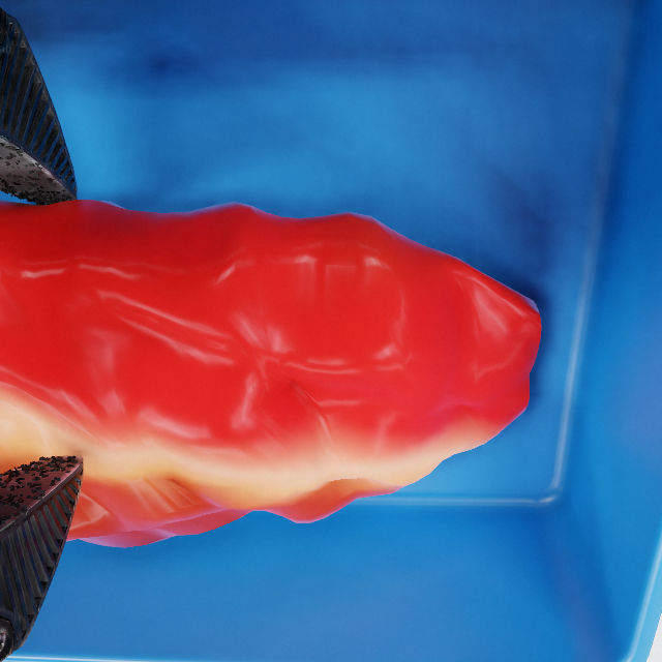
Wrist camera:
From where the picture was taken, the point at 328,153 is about 20 centimetres away.
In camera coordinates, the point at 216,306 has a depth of 16 centimetres.
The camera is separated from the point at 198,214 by 17 centimetres.
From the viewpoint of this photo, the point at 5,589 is 14 centimetres away.
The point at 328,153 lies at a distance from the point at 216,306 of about 7 centimetres.
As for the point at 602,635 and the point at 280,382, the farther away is the point at 602,635.
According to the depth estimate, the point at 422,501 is 27 centimetres from the camera.
